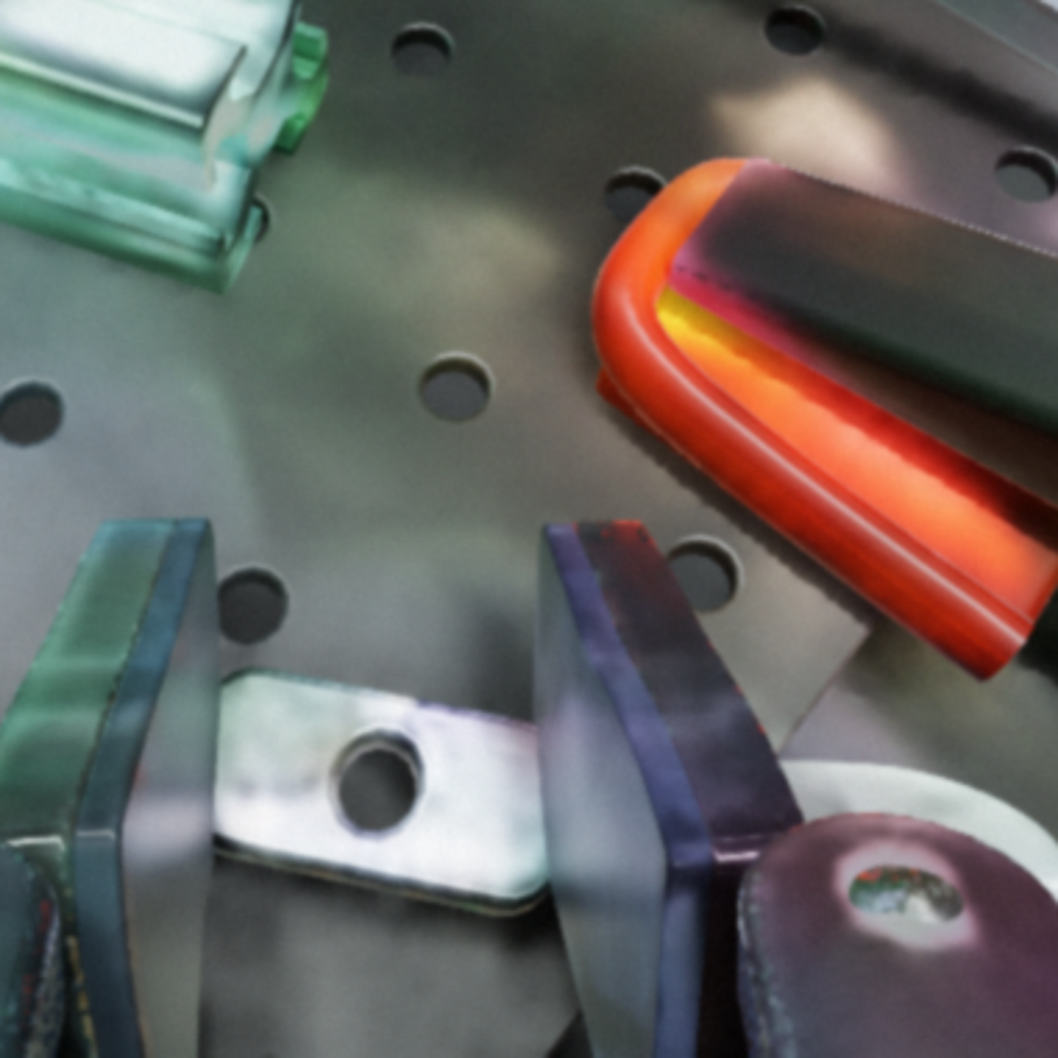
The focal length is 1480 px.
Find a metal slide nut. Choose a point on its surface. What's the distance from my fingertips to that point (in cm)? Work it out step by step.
Where the fingertips would meet: pixel (378, 645), depth ≈ 10.0 cm
Metal slide nut: pixel (452, 853), depth ≈ 9.5 cm
Ahead = object depth - fingertip depth = 9.5 - 10.0 = -0.5 cm
Right of the fingertips ≈ 0.5 cm
Down from the fingertips ≈ 1.2 cm
Distance = sqrt(ahead^2 + right^2 + down^2) = sqrt((-0.5)^2 + 0.5^2 + 1.2^2) = 1.4 cm
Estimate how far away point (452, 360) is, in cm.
12.8
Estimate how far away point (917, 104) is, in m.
0.139
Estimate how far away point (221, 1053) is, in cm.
10.3
